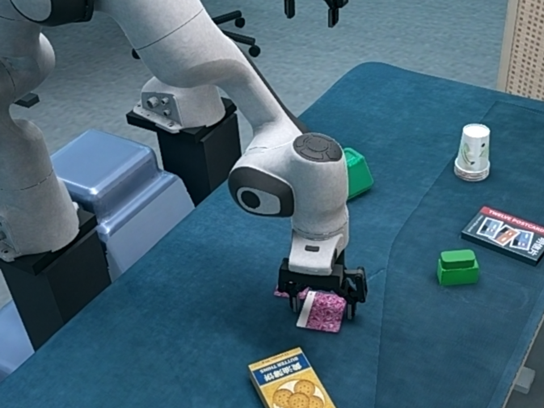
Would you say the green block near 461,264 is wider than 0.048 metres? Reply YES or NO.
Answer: YES
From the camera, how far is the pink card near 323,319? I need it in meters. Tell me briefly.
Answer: About 1.25 metres from the camera.
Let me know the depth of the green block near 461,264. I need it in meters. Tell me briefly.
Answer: About 1.28 metres from the camera.
